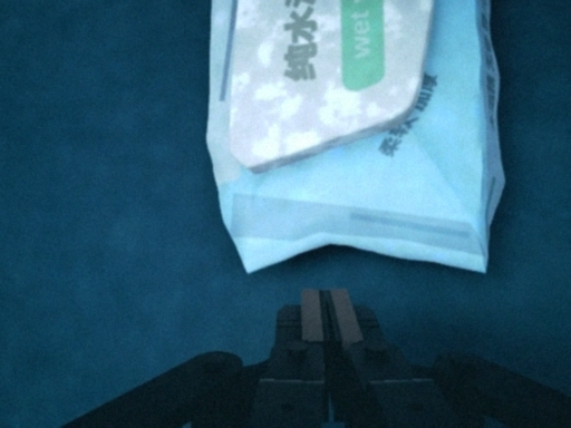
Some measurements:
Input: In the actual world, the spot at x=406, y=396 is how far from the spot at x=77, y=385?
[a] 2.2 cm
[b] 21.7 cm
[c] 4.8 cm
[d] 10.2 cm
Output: [b]
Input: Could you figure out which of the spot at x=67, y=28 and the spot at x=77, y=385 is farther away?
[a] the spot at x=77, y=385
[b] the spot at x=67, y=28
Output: [b]
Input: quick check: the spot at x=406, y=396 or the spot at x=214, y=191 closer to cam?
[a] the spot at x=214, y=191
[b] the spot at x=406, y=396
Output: [b]
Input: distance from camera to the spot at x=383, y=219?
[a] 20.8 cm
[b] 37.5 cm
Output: [a]
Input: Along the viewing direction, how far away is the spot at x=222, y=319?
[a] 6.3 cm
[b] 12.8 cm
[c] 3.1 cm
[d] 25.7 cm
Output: [d]
